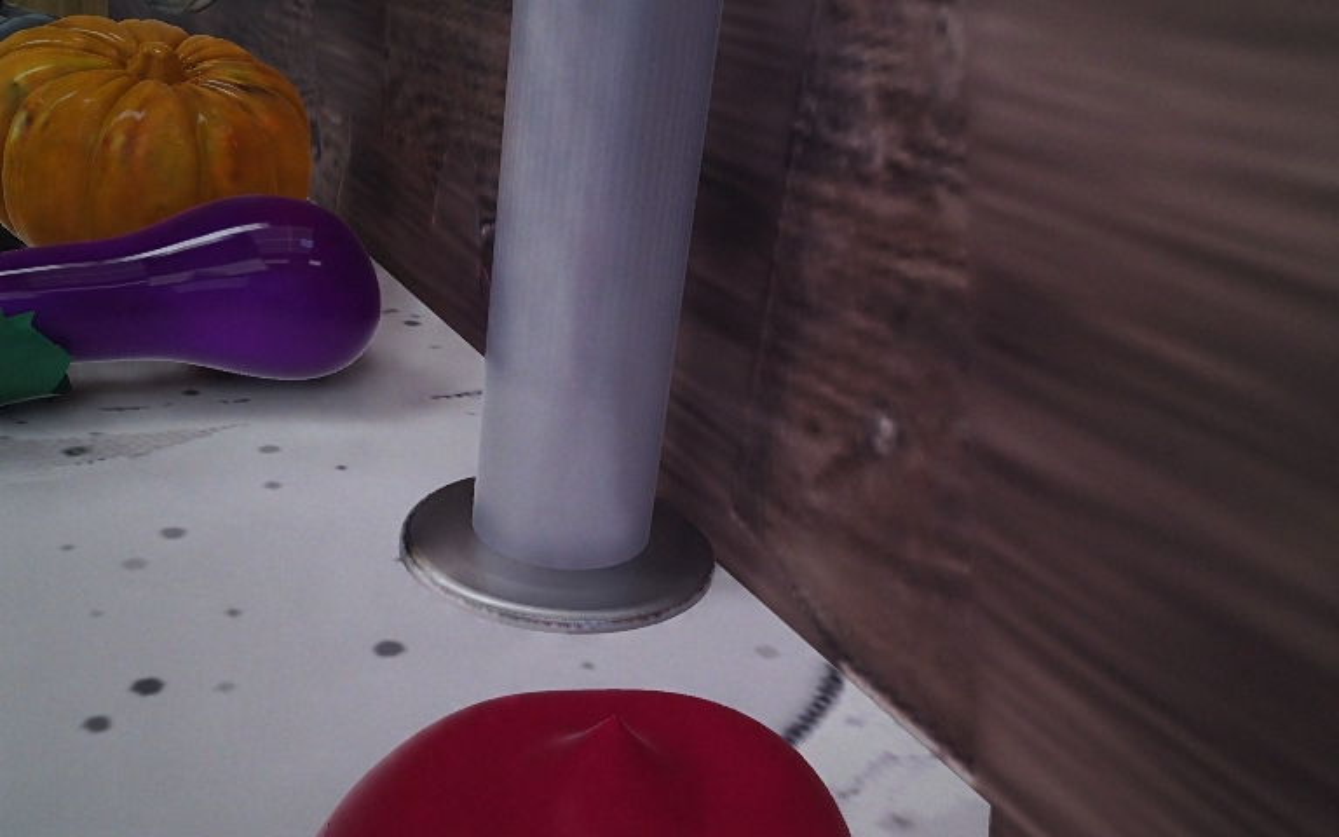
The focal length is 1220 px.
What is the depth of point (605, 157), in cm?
14.5
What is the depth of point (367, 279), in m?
0.212
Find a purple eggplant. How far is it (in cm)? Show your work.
Position in the image: (262, 276)
Opposite edges: (178, 212), (191, 364)
Size in pixels = sqrt((191 - 178)^2 + (364 - 212)^2) = 153 px
Physical size: about 2.5 cm
Depth = focal length * physical size / size in pixels = 1220 * 2.5 / 153 = 19.9 cm
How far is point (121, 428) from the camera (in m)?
0.195
